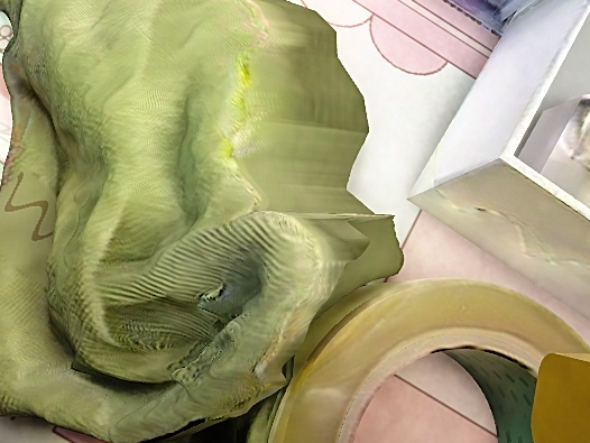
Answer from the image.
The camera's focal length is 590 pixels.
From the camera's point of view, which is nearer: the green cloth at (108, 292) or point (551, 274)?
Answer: The green cloth at (108, 292)
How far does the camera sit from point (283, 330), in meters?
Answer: 0.152 meters
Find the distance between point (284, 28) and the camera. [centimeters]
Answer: 21.0 centimeters
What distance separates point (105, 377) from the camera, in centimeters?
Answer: 17.6 centimeters
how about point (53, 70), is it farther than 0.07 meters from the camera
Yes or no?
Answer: Yes
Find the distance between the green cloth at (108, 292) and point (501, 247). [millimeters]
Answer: 147 millimeters
